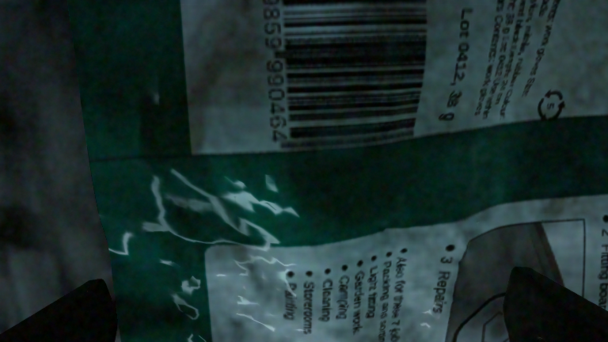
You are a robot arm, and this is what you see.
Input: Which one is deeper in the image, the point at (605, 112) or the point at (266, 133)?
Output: The point at (605, 112).
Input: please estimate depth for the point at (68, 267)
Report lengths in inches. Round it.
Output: 4 inches.
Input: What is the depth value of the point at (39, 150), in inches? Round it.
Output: 4 inches.
